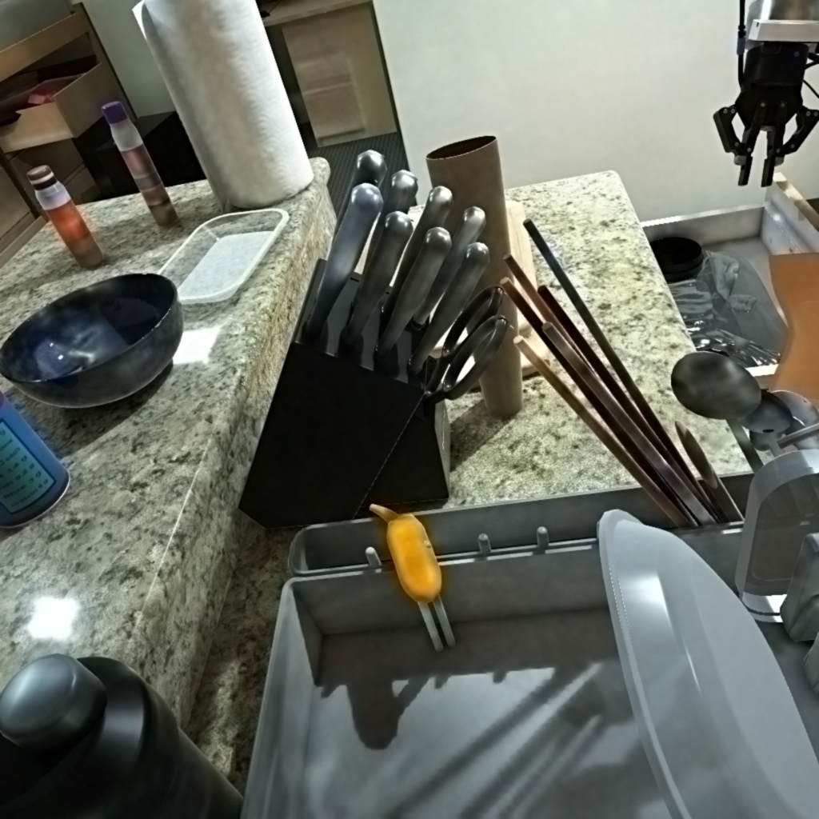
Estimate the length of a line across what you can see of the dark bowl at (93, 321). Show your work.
Real span ~ 18.3 cm
Edge pixels: (2, 375), (183, 315)
Apparent span = sqrt((183 - 2)**2 + (375 - 315)**2) = 191 px
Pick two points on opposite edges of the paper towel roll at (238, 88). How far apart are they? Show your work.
Real span ~ 15.0 cm
Edge pixels: (179, 115), (278, 71)
Apparent span = sqrt((278 - 179)**2 + (115 - 71)**2) = 108 px
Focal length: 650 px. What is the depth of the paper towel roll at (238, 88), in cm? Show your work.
Distance from the camera = focal length * real span / apparent span = 650 * 15.0 / 108 = 90.3 cm
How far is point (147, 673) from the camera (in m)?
0.46
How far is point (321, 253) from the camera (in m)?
1.02
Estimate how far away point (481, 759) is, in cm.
42.9
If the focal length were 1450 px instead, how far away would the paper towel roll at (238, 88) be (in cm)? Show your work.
Distance from the camera = focal length * real span / apparent span = 1450 * 15.0 / 108 = 201.4 cm
